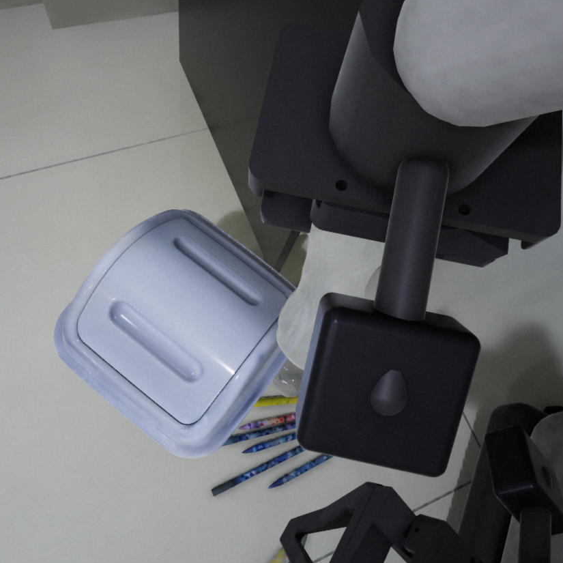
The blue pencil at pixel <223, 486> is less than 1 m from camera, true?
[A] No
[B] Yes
[B] Yes
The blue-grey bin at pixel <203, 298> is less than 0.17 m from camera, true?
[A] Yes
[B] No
[B] No
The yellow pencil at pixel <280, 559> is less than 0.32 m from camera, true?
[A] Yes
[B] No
[B] No
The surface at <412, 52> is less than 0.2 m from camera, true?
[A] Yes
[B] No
[A] Yes
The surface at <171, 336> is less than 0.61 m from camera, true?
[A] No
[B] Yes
[B] Yes
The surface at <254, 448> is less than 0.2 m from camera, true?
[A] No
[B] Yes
[A] No
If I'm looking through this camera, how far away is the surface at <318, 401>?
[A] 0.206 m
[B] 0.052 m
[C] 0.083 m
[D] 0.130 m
[D] 0.130 m
